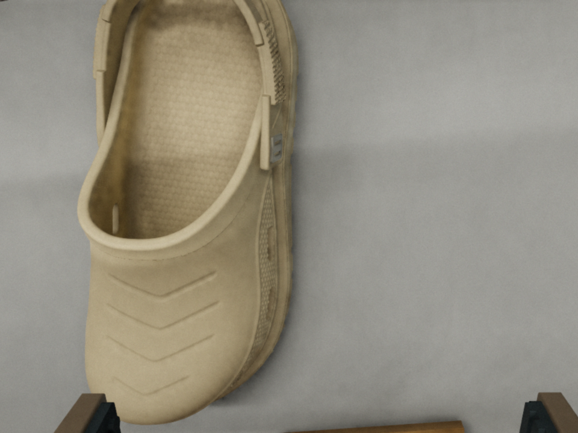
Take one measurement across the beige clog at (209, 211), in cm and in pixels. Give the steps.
True size ≈ 11.5 cm
Opposite edges: (77, 208), (291, 214)
Size in pixels = √((291 - 77)² + (214 - 208)²) = 214 px
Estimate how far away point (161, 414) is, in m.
0.279
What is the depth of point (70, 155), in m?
0.325
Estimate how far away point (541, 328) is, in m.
0.325
